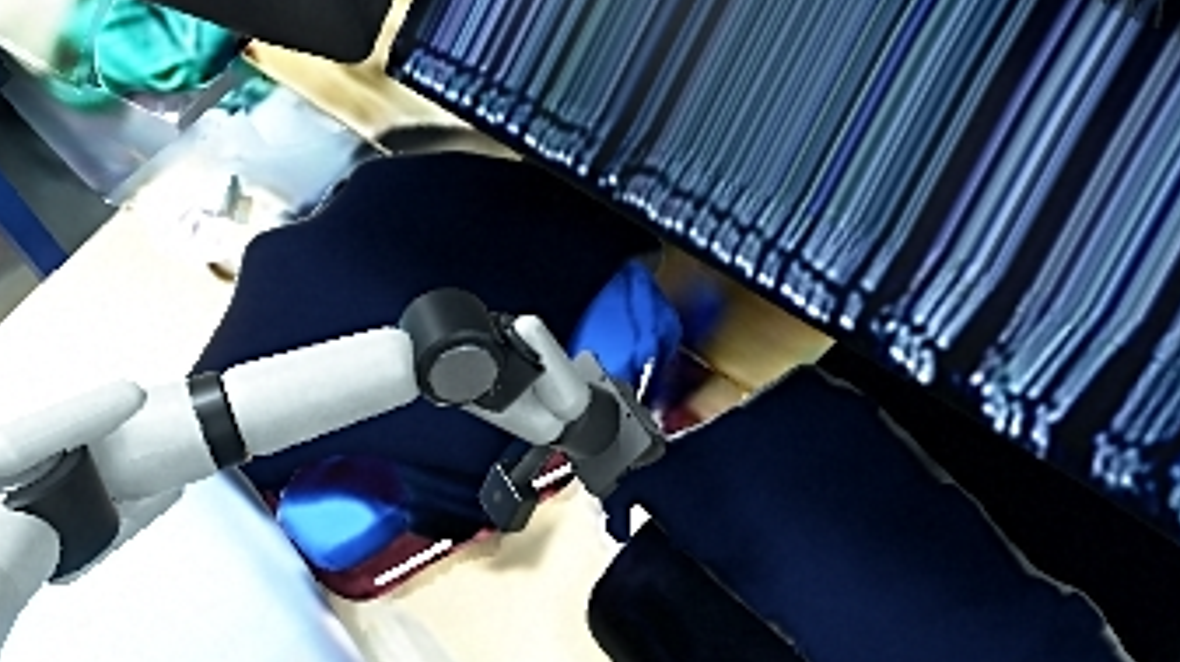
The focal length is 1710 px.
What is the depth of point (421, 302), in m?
1.161
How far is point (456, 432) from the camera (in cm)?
145.4
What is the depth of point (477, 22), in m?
1.053
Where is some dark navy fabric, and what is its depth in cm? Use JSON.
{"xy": [887, 649], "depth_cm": 130.9}
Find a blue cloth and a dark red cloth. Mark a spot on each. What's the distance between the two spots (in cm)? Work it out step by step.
Blue cloth: pixel (316, 506), depth ≈ 145.4 cm
Dark red cloth: pixel (351, 583), depth ≈ 146.4 cm
Gap in the image plane ≈ 7.1 cm
Depth gap = 146.4 − 145.4 = 1.0 cm
Straight-line distance = √(gap in the image plane² + depth gap²) = √(7.1² + 1.0²) = 7.2 cm
